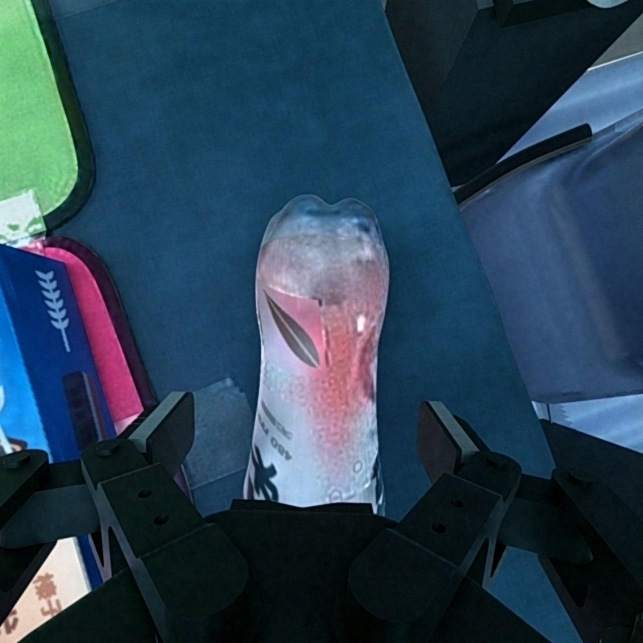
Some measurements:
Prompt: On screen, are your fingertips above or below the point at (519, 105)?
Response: below

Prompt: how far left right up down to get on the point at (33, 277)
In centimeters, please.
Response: 13.9 cm to the left, 4.8 cm up

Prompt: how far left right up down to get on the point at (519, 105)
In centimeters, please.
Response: 20.1 cm to the right, 19.4 cm up

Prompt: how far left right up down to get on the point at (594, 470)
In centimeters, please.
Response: 27.2 cm to the right, 15.1 cm down

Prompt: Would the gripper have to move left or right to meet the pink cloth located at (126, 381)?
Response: left

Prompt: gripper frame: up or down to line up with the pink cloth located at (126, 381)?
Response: down

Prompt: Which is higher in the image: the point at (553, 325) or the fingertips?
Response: the point at (553, 325)

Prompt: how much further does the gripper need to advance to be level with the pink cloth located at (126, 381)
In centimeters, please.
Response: 7.0 cm

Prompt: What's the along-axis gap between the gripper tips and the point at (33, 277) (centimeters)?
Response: 5.5 cm

